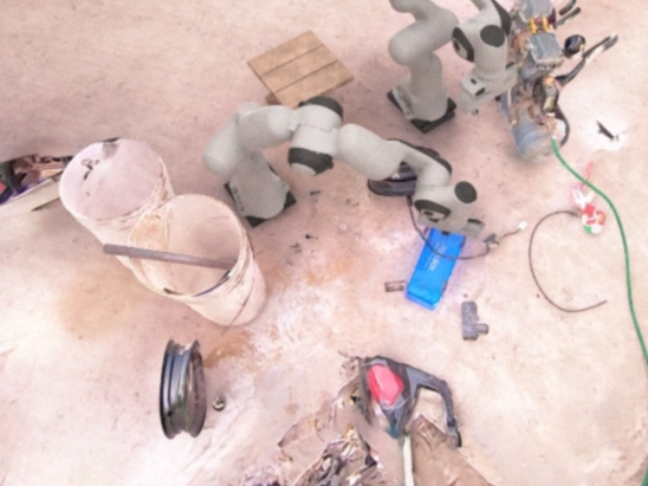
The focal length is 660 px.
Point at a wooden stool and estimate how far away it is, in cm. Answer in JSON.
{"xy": [308, 70], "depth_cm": 225.6}
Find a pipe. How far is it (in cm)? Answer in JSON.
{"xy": [135, 252], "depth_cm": 173.0}
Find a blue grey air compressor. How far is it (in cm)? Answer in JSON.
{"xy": [527, 44], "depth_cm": 203.9}
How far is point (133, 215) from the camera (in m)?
1.82
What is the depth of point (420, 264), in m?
2.09
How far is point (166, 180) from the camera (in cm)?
191.4
